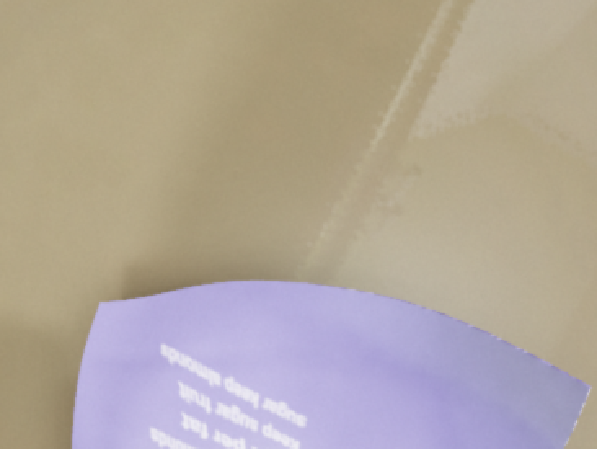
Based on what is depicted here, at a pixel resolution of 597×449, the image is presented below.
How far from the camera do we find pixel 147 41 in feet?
0.37

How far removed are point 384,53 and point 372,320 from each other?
65 mm

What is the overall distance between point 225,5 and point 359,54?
3.1 cm

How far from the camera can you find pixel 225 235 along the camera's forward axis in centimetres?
10.4

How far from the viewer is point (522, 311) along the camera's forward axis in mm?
105

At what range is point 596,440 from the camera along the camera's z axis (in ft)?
0.33

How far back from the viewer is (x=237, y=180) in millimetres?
107

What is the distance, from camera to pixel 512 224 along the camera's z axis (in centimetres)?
10.9

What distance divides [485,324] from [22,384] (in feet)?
0.29

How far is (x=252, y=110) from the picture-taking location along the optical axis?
11.1 centimetres

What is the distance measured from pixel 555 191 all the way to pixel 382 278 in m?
0.04

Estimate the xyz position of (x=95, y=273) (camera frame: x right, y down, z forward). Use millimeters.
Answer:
(-38, 10, 101)

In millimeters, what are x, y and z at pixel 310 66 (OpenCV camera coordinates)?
(3, -33, 114)

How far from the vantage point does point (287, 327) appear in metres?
0.08

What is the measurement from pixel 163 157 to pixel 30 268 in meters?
0.03

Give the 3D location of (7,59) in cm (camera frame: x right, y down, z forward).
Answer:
(-6.5, -3.6, 10.9)

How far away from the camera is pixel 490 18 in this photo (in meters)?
0.12

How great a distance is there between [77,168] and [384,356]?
2.73 inches
